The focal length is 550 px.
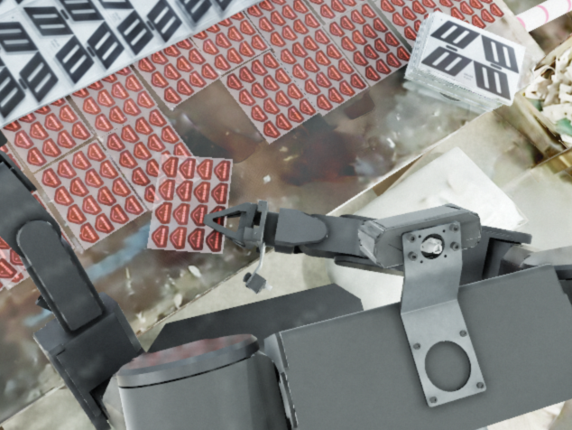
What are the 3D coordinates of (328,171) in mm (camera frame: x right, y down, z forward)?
(81, -83, 1040)

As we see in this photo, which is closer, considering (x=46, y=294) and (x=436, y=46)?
(x=46, y=294)

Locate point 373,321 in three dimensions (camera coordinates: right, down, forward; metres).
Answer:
(0.072, 0.087, 0.448)

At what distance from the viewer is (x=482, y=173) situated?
189.2 centimetres

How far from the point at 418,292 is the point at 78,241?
26.32 inches

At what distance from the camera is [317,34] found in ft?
3.667

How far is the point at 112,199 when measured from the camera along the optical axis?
956mm

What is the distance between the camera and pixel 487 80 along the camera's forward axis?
3.372 ft

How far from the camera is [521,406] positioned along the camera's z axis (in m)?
0.448

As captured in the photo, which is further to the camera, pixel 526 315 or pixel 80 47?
pixel 80 47

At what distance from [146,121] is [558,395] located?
800mm

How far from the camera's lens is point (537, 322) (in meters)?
0.471

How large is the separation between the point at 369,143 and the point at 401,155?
69mm

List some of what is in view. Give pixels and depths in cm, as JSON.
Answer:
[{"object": "red sticker sheet", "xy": [192, 177], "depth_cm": 91.0}]

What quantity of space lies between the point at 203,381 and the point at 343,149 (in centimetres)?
71.6

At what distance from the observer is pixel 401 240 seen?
423mm

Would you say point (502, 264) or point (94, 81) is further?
point (94, 81)

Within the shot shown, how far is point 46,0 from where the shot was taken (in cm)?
103.3
